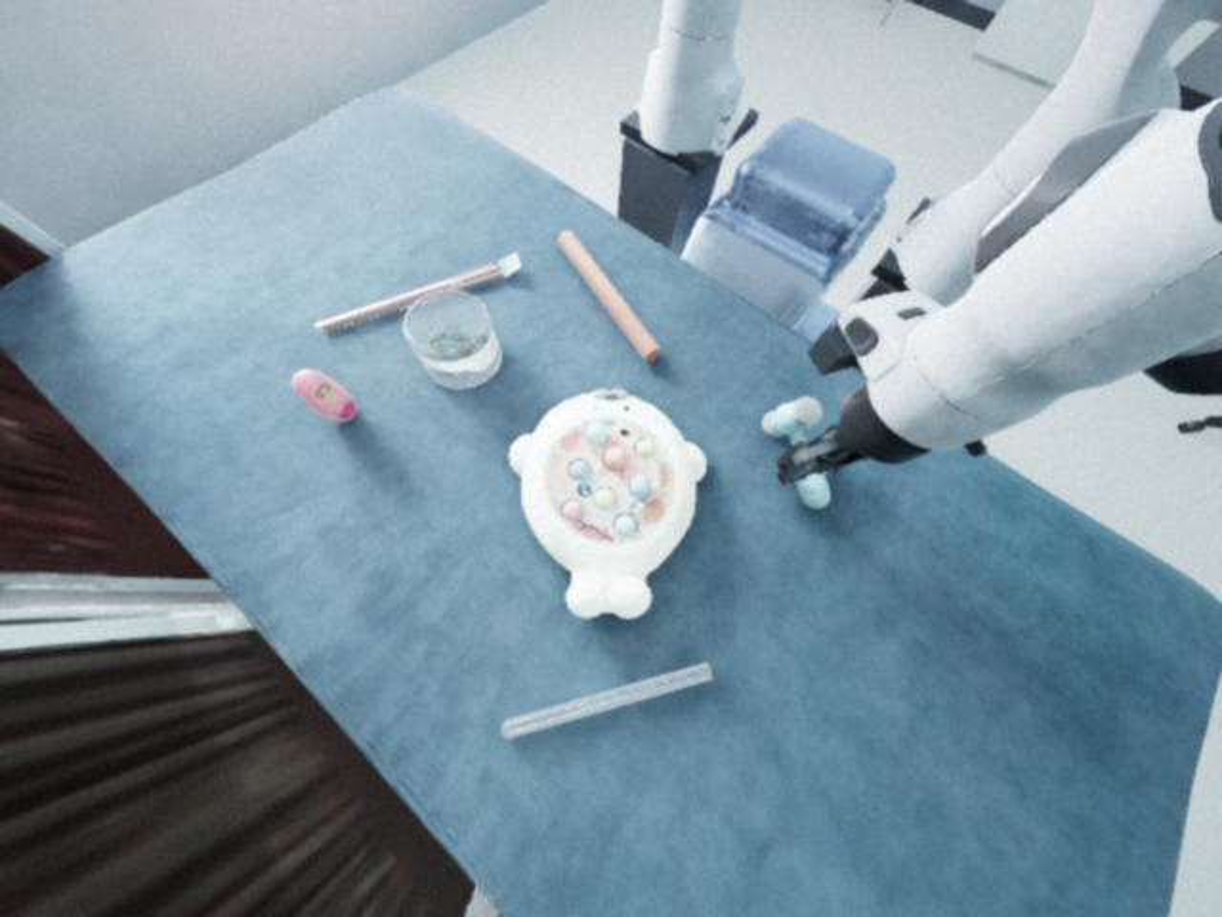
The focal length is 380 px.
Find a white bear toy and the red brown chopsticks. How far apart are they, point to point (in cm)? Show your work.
White bear toy: at (596, 499), depth ~ 39.3 cm
Red brown chopsticks: at (466, 283), depth ~ 53.7 cm
Gap in the image plane ~ 34.2 cm
Depth gap = 53.7 - 39.3 = 14.4 cm
Distance = sqrt(gap in the image plane**2 + depth gap**2) = sqrt(34.2**2 + 14.4**2) = 37.1 cm
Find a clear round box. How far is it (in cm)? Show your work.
Position in the image: (466, 344)
Opposite edges: (435, 292), (466, 383)
Size in pixels = sqrt((466 - 435)**2 + (383 - 292)**2) = 96 px
Physical size ~ 11.0 cm
Distance = focal length * physical size / size in pixels = 380 * 11.0 / 96 = 43.5 cm
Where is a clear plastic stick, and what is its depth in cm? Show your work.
Position in the image: (569, 709)
Opposite edges: (502, 730), (711, 670)
Size in pixels = sqrt((711 - 502)**2 + (730 - 670)**2) = 217 px
Physical size ~ 20.3 cm
Distance = focal length * physical size / size in pixels = 380 * 20.3 / 217 = 35.5 cm
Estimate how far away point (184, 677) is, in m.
0.381
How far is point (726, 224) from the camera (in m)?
0.703
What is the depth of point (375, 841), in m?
0.459
